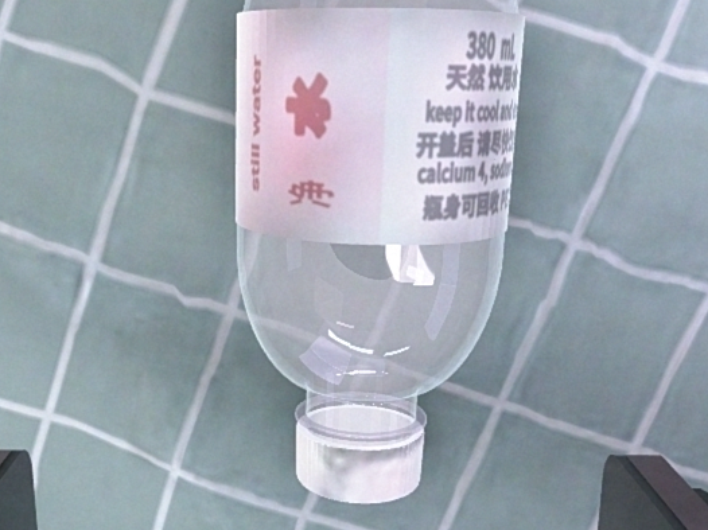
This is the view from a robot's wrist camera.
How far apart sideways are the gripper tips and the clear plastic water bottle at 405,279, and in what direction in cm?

The lateral offset of the clear plastic water bottle at 405,279 from the gripper fingertips is 1.8 centimeters to the right.

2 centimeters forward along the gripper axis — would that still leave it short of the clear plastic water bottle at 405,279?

Yep

